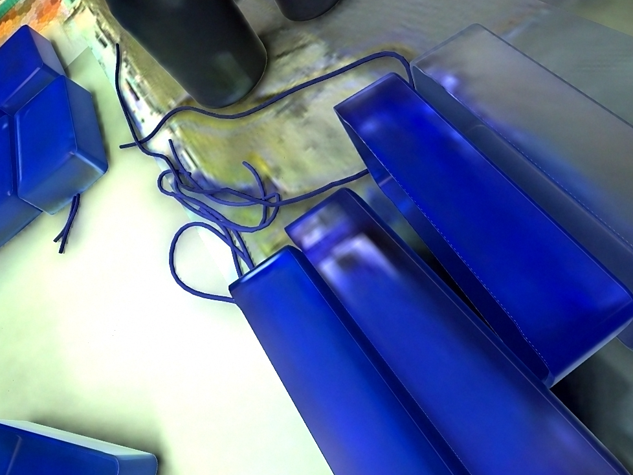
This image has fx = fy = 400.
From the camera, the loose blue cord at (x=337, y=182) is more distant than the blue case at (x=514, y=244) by 123mm.
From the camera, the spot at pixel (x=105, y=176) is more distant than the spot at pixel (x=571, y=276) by 254mm.
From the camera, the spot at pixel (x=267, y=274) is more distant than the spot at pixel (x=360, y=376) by 31mm.
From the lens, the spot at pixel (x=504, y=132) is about 146mm away.
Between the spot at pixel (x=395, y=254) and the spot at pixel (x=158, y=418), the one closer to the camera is the spot at pixel (x=395, y=254).
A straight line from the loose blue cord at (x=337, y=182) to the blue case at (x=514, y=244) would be 138mm long.
